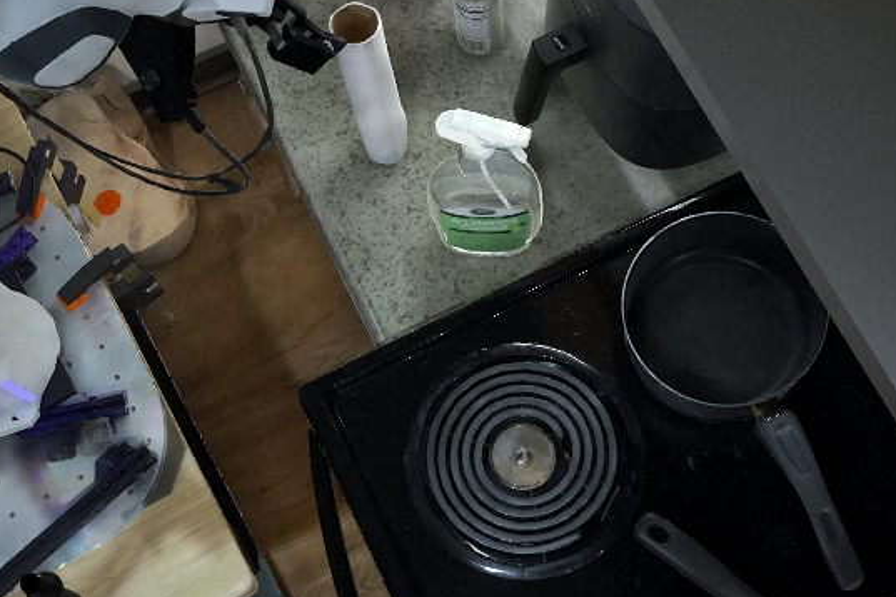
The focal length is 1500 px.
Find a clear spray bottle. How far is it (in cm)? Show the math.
Pixel: (479, 192)
Opposite edges: (427, 200), (542, 200)
Size in pixels = 542 - 427 = 115 px
Actual size: about 11.6 cm
Distance from the camera = focal length * actual size / size in pixels = 1500 * 11.6 / 115 = 151.3 cm
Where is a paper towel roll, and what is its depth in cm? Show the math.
Pixel: (361, 80)
Opposite edges: (347, 90), (393, 76)
Size in pixels = sqrt((393 - 347)^2 + (90 - 76)^2) = 48 px
Actual size: about 4.8 cm
Distance from the camera = focal length * actual size / size in pixels = 1500 * 4.8 / 48 = 150.0 cm
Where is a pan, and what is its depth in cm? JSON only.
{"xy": [681, 544], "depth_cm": 133.9}
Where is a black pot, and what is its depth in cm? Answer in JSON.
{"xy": [726, 314], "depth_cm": 149.4}
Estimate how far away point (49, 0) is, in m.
1.08
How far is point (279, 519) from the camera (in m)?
2.41
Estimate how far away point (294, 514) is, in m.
2.41
